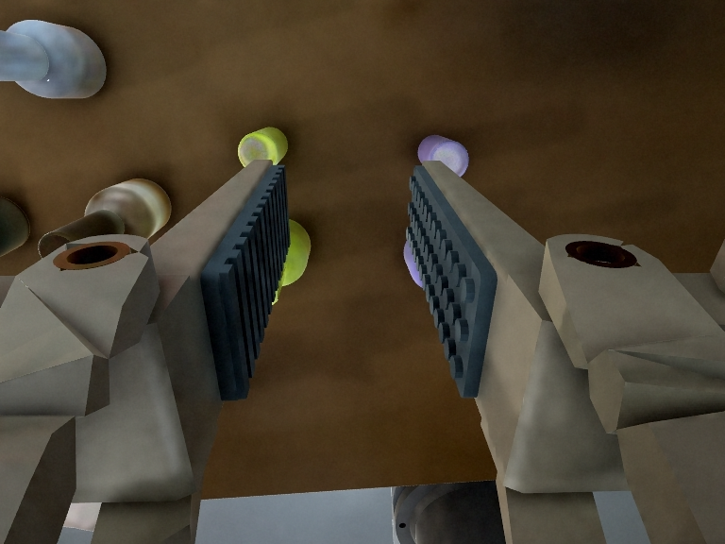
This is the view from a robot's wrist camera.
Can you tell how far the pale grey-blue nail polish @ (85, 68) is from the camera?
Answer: 18.6 centimeters
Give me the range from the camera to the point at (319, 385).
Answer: 27.6 centimeters
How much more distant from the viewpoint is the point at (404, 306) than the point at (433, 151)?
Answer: 6.9 centimeters
